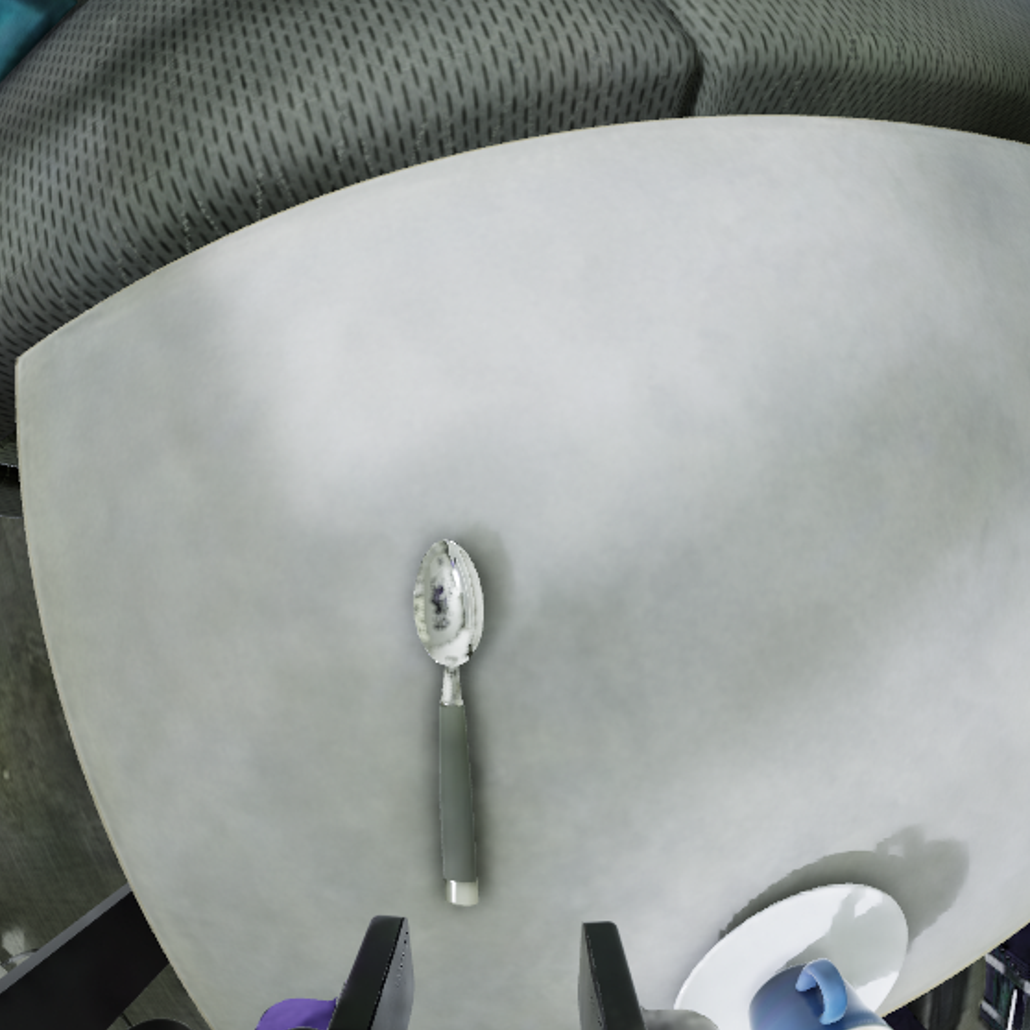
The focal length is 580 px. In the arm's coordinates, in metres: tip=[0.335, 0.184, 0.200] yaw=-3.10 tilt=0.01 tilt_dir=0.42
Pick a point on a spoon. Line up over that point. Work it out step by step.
Spoon: at (460, 595)
Spot straight below the gripper: (511, 752)
Gap right in the picture ≈ -0.020 m
Gap up in the picture ≈ 0.069 m
Picture right, in the arm's axes = (cos(yaw), sin(yaw)) = (cos(-3.10), sin(-3.10)) = (-0.999, -0.042)
Picture up, in the arm's axes = (-sin(yaw), cos(yaw)) = (0.042, -0.999)
Move = gap right × picture right + gap up × picture up = -0.020 × (-0.999, -0.042) + 0.069 × (0.042, -0.999) = (0.023, -0.068) m
Goal = tip + move = (0.335, 0.184) + (0.023, -0.068) = (0.358, 0.116) m
Distance to move = √(0.023² + (-0.068)²) = 0.072 m
Lined up before the move (within 0.02 m)? 0.072 ≥ 0.02, so no
